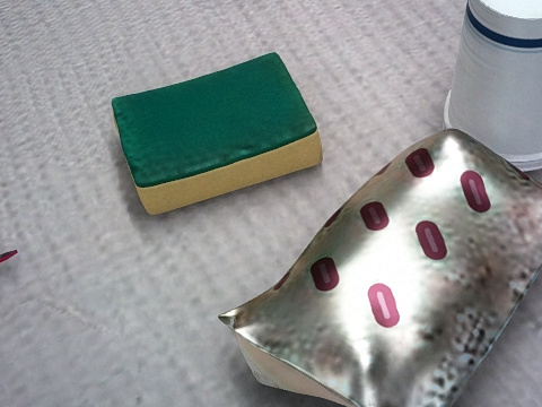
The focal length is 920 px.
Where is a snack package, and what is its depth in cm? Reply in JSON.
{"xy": [367, 339], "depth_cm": 36.5}
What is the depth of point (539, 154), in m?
0.46
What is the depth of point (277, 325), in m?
0.38
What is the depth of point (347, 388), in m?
0.36
